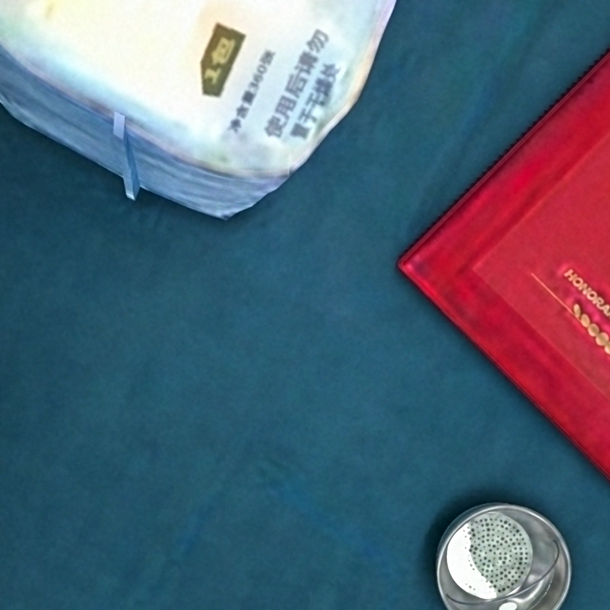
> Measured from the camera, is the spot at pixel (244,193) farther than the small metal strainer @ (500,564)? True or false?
false
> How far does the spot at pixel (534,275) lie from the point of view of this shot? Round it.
27 cm
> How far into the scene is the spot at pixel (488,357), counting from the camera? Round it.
28 cm
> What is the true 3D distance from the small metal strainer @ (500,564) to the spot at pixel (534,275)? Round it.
12 cm
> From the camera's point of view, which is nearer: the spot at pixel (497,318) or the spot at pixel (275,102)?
the spot at pixel (275,102)
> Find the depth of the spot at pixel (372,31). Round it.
18 cm
